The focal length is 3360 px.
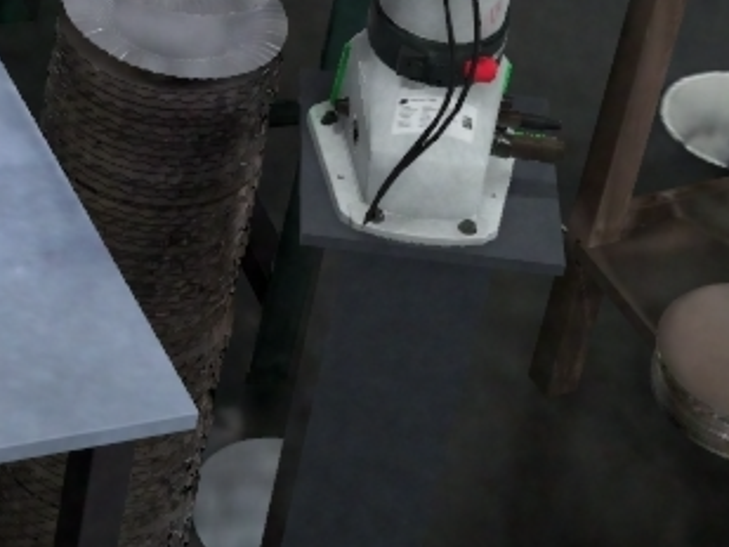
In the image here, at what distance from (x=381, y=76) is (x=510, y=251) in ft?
0.606

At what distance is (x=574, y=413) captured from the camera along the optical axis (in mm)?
3915

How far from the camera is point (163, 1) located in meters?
3.117

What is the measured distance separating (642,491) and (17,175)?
1210 mm

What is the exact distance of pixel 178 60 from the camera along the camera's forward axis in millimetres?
3118

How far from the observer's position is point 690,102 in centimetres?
442.6

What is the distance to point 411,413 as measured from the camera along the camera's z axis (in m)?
3.033

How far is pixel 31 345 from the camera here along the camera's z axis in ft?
8.715

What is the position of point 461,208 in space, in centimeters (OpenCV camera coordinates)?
(8.2, -5.5, 285.4)

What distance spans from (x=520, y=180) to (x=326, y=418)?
11.38 inches

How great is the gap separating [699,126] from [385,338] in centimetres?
149.6

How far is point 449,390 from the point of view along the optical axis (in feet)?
9.894

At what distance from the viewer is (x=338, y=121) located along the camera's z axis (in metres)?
2.938

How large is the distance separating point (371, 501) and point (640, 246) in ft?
2.616

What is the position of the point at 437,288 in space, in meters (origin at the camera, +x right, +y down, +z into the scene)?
(0.064, 0.013, 2.939)

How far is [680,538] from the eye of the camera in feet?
12.416

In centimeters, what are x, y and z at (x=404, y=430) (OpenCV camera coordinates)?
(3.6, 14.2, 304.6)
